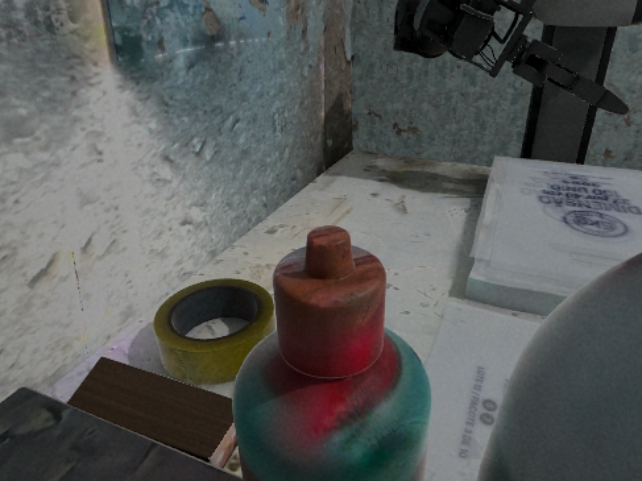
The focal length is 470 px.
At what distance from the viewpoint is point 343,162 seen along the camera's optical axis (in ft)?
3.262

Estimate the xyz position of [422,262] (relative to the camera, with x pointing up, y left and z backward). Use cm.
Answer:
(-3.1, -13.9, -63.8)

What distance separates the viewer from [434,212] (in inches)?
30.40

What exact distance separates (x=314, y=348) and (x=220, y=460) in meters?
0.258

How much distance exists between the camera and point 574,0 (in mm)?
801

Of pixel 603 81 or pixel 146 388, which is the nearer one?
pixel 146 388

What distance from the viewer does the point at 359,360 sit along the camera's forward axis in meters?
0.170

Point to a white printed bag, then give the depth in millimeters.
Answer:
(488,222), 658 millimeters

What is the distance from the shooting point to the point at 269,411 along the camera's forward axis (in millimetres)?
176

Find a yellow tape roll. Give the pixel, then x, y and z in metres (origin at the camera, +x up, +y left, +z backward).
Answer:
(244,295), at (-0.061, 0.084, -0.521)

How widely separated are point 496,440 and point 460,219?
2.097 feet

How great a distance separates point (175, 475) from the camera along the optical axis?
345 mm

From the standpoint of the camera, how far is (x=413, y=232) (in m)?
0.714

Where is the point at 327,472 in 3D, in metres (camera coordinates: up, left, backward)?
(-0.081, -0.002, -0.165)

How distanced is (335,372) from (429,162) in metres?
0.868

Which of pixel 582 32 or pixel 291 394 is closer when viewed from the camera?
pixel 291 394

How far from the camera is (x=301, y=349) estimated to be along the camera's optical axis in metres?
0.168

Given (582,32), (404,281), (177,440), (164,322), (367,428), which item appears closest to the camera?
(367,428)

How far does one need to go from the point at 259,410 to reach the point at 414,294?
16.56 inches
